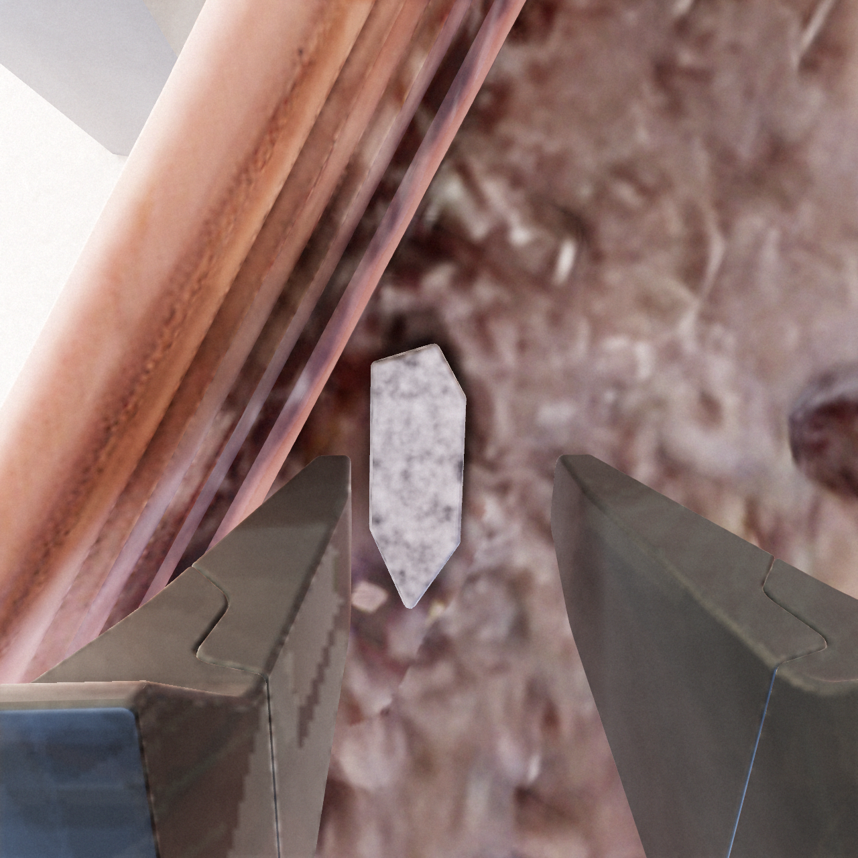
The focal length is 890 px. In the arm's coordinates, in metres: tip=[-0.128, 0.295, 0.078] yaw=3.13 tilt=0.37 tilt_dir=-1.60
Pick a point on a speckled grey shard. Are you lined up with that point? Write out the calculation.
Speckled grey shard: pixel (421, 459)
Spot straight below the gripper: (438, 474)
Gap right in the picture: about -0.002 m
Gap up in the picture: about 0.002 m
Picture right, in the arm's axes = (cos(yaw), sin(yaw)) = (cos(3.13), sin(3.13)) = (-1.000, 0.012)
Picture up, in the arm's axes = (-sin(yaw), cos(yaw)) = (-0.012, -1.000)
Move = gap right * picture right + gap up * picture up = -0.002 * (-1.000, 0.012) + 0.002 * (-0.012, -1.000) = (0.002, -0.002) m
Goal = tip + move = (-0.128, 0.295) + (0.002, -0.002) = (-0.126, 0.293) m
Length of the move = sqrt(0.002^2 + (-0.002)^2) = 0.003 m
Lined up (within 0.02 m)? 0.003 < 0.02, so yes
